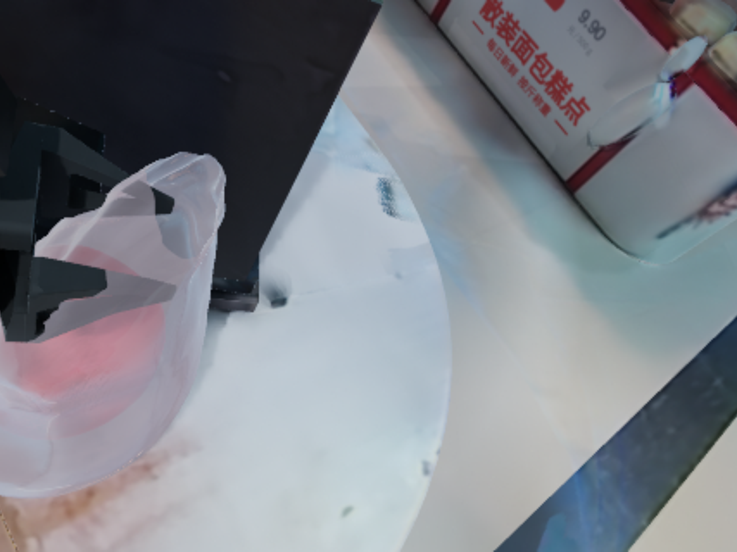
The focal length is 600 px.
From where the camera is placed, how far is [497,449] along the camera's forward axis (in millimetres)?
1705

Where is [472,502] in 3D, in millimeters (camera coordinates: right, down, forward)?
(276, 605, 1586)

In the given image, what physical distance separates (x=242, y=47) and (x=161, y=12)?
2.09 inches

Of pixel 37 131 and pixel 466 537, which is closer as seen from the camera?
pixel 37 131

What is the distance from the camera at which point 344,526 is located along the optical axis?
2.028ft

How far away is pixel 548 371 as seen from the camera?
1934 mm

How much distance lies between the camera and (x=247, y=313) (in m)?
0.700

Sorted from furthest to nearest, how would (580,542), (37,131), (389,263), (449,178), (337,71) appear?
1. (449,178)
2. (580,542)
3. (389,263)
4. (337,71)
5. (37,131)

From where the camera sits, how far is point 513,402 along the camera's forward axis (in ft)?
5.948

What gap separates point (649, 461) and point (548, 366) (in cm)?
43.8

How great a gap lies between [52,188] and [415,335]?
515mm

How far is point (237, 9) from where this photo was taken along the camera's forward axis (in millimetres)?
371

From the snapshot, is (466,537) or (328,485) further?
(466,537)

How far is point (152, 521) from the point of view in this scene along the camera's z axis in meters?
0.551

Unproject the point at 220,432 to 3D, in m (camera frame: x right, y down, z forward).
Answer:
(-0.154, 0.162, 0.617)

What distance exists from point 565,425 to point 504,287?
0.493 m

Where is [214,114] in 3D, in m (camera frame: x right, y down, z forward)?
(-0.114, -0.120, 0.443)

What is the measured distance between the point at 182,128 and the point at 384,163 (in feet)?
1.666

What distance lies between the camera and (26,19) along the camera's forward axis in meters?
0.367

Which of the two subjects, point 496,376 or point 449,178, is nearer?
point 496,376

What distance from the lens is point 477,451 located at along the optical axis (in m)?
1.674

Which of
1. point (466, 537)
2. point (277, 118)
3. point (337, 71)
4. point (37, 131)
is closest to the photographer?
point (37, 131)

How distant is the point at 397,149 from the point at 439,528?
1.309 metres
